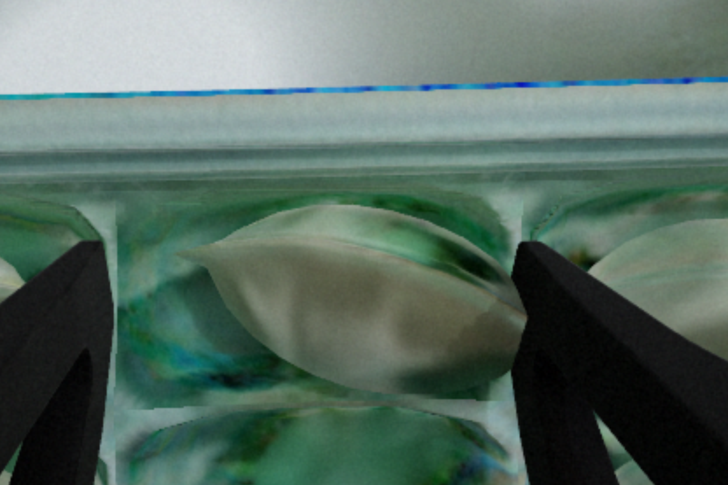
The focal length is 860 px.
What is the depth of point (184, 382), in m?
0.134
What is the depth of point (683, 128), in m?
0.114
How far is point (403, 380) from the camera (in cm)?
12.3
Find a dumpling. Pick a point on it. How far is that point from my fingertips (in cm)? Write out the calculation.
Where the fingertips would meet: at (309, 277), depth ≈ 11.8 cm
Dumpling: at (440, 293), depth ≈ 11.2 cm
Ahead = object depth − fingertip depth = 11.2 − 11.8 = -0.6 cm
Right of the fingertips ≈ 1.7 cm
Down from the fingertips ≈ 0.2 cm
Straight-line distance = √(ahead² + right² + down²) = √((-0.6)² + 1.7² + 0.2²) = 1.8 cm
